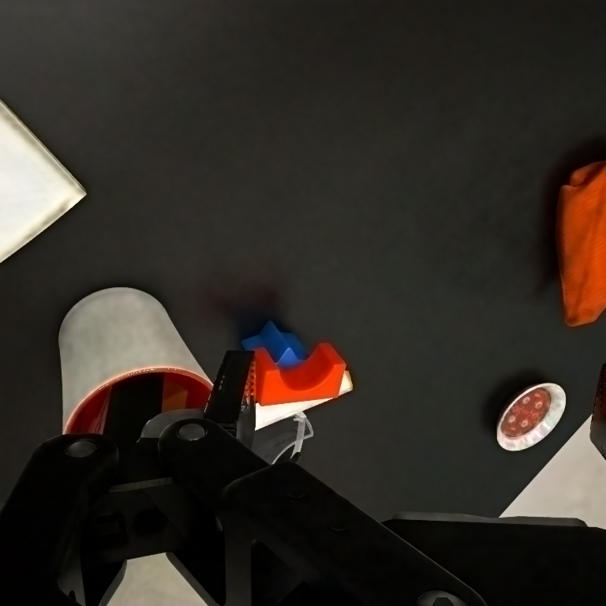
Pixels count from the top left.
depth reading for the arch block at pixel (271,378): 425 mm
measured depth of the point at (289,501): 91 mm
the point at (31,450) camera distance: 461 mm
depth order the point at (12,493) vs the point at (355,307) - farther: the point at (355,307)
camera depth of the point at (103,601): 109 mm
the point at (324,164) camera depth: 444 mm
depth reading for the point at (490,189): 515 mm
